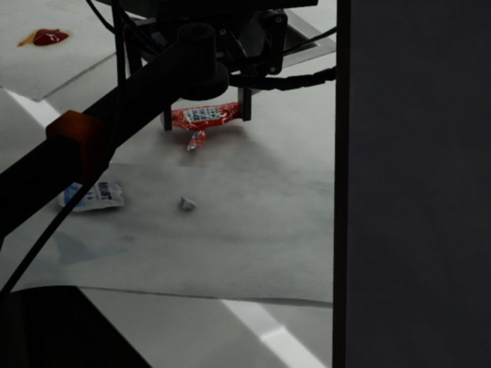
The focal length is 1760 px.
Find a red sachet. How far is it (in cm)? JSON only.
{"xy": [202, 120], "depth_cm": 153.7}
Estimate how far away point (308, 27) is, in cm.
171.3
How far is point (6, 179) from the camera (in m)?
0.92
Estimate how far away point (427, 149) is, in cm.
81.6
